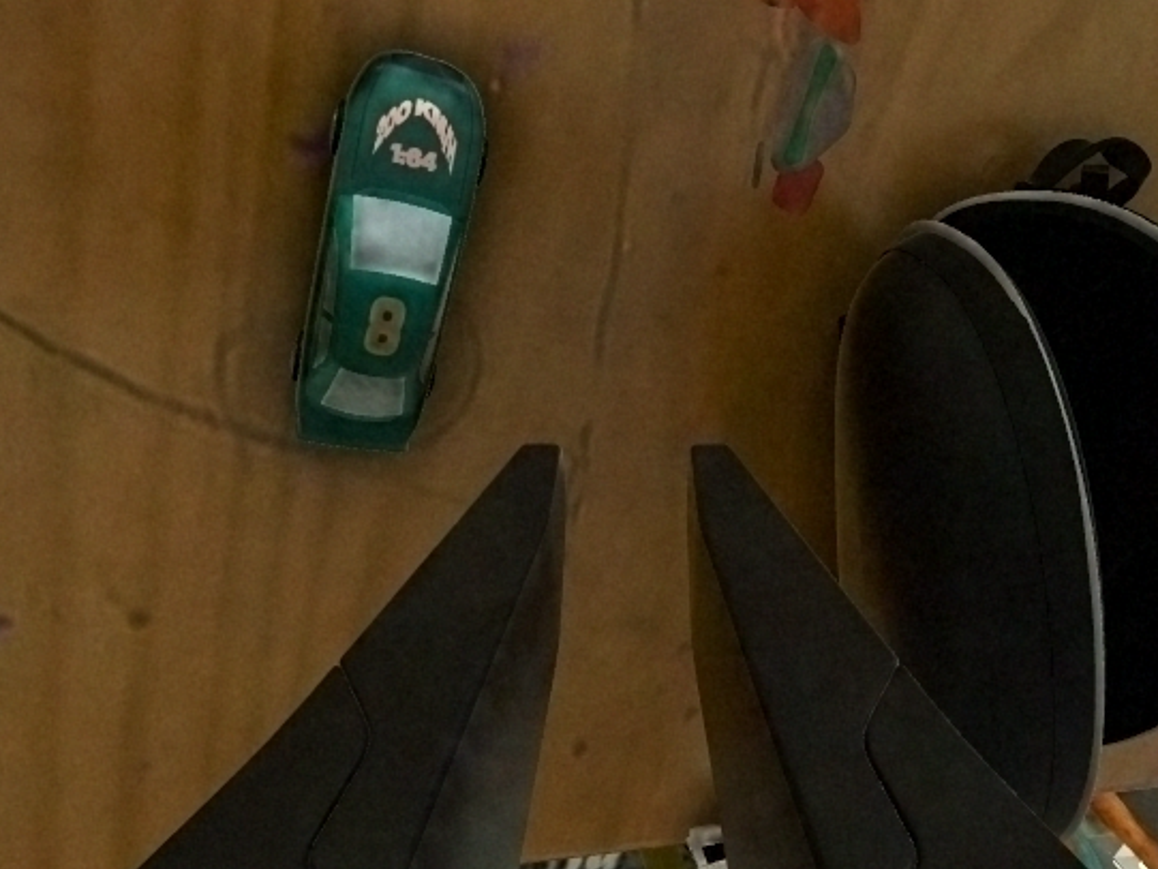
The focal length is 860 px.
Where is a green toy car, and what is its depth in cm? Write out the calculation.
Pixel: (388, 264)
Edge pixels: (356, 449), (424, 56)
Apparent span = sqrt((424 - 356)^2 + (449 - 56)^2) = 399 px
Real span: about 7.0 cm
Depth = focal length * real span / apparent span = 860 * 7.0 / 399 = 15.1 cm
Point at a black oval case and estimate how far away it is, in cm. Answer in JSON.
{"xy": [1062, 555], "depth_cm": 14.5}
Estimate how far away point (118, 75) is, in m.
0.14
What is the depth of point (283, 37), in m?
0.14
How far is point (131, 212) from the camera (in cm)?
14.6
